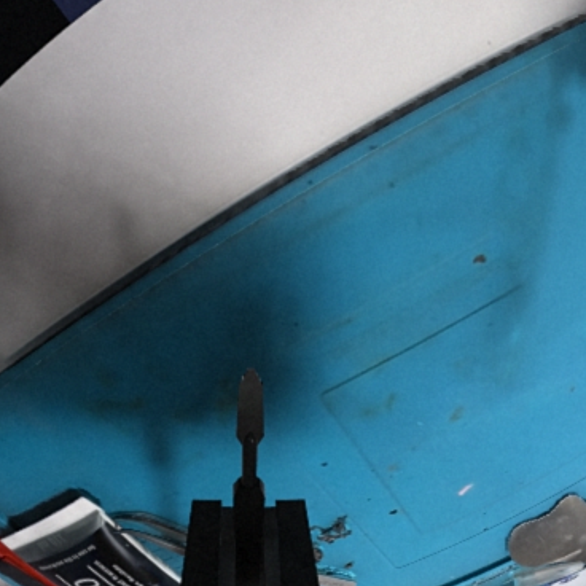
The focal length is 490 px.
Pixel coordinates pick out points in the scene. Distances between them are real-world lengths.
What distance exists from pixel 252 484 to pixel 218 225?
64mm

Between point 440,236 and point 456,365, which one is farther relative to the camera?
point 456,365

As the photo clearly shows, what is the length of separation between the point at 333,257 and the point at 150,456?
9.3cm

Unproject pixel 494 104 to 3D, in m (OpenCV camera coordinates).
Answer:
(0.053, -0.049, 0.114)

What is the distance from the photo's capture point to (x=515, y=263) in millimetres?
136

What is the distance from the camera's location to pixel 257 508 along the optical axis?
9.4 centimetres

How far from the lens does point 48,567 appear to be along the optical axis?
167 mm

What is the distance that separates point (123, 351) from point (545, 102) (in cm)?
13.9

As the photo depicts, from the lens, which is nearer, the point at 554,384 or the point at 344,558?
the point at 554,384

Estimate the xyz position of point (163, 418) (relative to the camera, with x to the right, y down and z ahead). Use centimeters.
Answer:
(-4.1, 4.0, 15.1)

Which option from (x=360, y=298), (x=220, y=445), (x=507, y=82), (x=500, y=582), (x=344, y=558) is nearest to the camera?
(x=507, y=82)

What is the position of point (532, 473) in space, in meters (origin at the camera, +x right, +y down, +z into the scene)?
(0.102, 0.074, 0.182)

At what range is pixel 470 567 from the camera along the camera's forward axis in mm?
213

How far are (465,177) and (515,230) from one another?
23mm

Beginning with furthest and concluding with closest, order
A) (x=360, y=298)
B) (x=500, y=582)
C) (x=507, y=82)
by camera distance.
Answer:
1. (x=500, y=582)
2. (x=360, y=298)
3. (x=507, y=82)

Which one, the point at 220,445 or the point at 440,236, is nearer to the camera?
the point at 440,236

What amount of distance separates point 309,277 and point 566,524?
185 mm

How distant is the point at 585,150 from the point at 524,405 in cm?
9.0

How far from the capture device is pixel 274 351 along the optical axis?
0.143 m

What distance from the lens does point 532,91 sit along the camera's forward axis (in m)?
0.113

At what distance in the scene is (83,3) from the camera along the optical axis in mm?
668

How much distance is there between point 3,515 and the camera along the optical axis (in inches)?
6.75

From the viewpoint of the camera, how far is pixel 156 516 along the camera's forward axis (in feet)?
0.573
